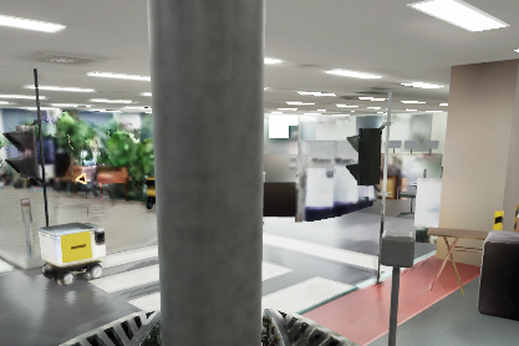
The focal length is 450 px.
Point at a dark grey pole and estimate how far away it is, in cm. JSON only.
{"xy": [209, 74], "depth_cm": 6.4}
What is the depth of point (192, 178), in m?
0.067
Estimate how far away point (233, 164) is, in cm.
6.8
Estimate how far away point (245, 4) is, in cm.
6.4
